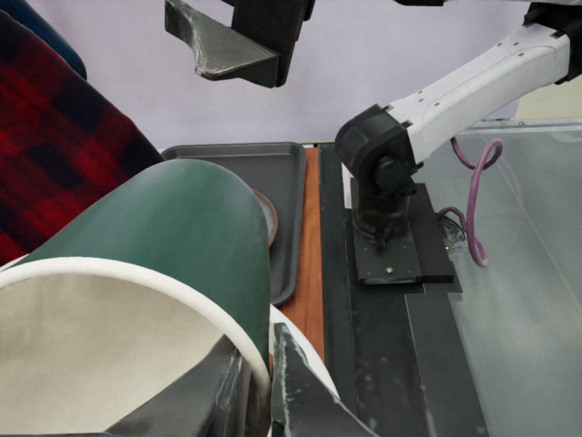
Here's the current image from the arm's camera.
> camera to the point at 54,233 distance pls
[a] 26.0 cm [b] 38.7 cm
b
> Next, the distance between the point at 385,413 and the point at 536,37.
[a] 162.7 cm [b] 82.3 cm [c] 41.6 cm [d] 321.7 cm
c
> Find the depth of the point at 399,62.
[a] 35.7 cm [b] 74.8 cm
b
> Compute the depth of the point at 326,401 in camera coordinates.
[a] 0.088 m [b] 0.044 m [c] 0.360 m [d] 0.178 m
a
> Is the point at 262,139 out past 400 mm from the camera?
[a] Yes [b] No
a
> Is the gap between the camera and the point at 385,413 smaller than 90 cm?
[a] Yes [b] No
a
